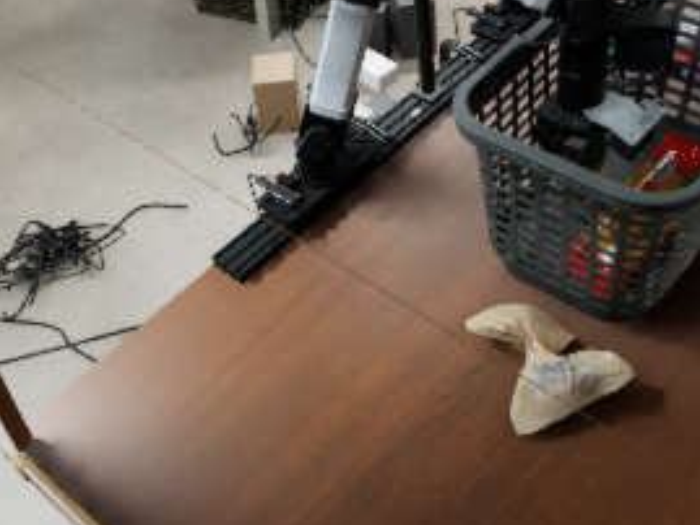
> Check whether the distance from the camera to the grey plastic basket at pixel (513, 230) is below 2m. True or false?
true
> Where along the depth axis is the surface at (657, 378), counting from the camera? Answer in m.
1.25
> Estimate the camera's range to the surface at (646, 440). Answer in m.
1.20
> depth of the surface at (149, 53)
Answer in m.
3.02
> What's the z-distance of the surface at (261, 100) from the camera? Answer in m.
2.63
